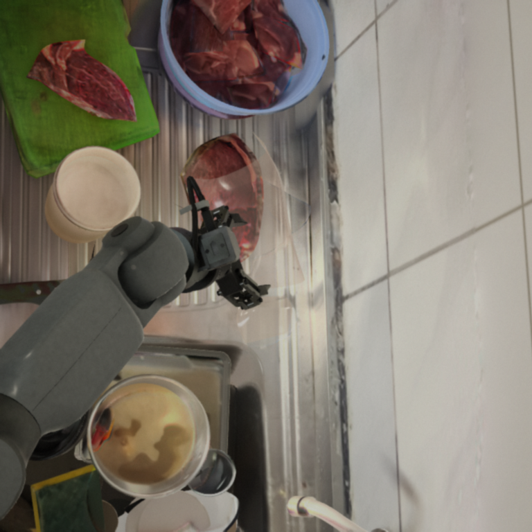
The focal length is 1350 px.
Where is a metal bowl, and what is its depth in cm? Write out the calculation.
Position in the image: (150, 418)
Edge pixels: (86, 436), (210, 436)
Size in pixels = 210 - 86 = 124 px
True size: about 16.6 cm
Distance from the camera = focal length * true size / size in pixels = 1350 * 16.6 / 124 = 180.7 cm
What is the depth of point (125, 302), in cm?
144.8
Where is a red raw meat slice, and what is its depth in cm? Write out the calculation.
Position in the image: (64, 65)
Edge pixels: (41, 50), (134, 104)
Size in pixels = sqrt((134 - 41)^2 + (104 - 50)^2) = 108 px
True size: about 14.3 cm
Distance from the camera = focal length * true size / size in pixels = 1350 * 14.3 / 108 = 178.8 cm
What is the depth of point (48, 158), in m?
1.819
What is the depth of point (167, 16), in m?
1.887
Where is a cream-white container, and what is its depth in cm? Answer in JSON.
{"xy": [92, 198], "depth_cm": 172.8}
